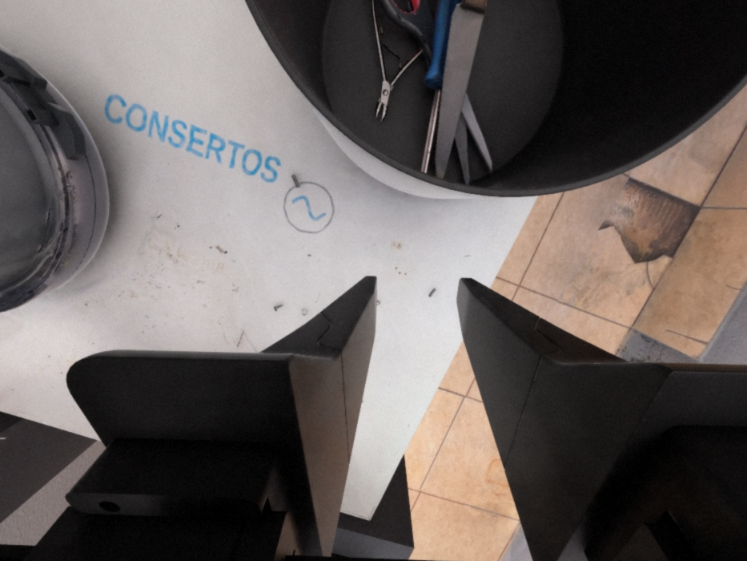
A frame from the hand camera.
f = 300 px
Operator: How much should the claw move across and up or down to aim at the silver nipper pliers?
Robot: left by 0.6 inches / up by 2.9 inches
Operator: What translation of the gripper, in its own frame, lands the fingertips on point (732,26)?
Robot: right by 5.0 inches / up by 3.5 inches / forward by 2.4 inches
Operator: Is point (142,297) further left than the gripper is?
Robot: yes
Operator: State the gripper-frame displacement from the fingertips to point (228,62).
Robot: left by 5.4 inches / up by 3.7 inches / forward by 7.2 inches
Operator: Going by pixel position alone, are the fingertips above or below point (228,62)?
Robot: below
